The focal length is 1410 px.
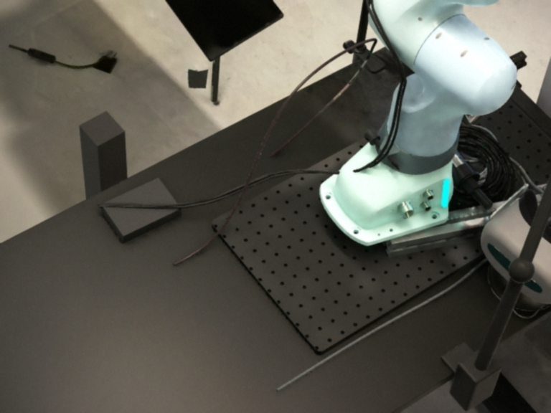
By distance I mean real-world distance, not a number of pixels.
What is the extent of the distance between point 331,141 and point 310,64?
3.560 ft

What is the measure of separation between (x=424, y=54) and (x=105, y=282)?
639 millimetres

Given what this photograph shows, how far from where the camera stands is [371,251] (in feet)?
7.545

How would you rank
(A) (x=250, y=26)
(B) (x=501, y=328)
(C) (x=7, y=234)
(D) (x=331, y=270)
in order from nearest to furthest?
(B) (x=501, y=328) < (D) (x=331, y=270) < (A) (x=250, y=26) < (C) (x=7, y=234)

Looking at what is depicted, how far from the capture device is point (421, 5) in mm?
1989

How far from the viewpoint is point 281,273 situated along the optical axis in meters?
2.265

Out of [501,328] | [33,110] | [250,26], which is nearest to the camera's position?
[501,328]

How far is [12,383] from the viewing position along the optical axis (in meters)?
2.135

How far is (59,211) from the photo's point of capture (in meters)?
3.200

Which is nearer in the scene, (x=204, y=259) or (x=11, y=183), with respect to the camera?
(x=204, y=259)

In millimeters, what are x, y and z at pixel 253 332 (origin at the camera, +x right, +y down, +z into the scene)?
(-34, 198, 2211)

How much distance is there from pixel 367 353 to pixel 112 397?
40.1 centimetres

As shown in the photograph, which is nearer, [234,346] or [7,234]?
[234,346]

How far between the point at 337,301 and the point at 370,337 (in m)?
0.078

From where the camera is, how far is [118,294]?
2.240 meters

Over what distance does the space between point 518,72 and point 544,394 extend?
35.94 inches

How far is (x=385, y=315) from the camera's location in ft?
7.342

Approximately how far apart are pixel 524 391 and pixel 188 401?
1083 millimetres

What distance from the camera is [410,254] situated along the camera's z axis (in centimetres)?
230.0

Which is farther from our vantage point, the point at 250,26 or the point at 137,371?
the point at 250,26

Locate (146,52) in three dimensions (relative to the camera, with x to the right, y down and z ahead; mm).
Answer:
(-320, -383, 3499)

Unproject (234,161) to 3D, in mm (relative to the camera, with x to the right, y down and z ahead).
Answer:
(-71, -77, 2410)

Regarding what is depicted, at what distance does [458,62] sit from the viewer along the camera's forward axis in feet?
6.503
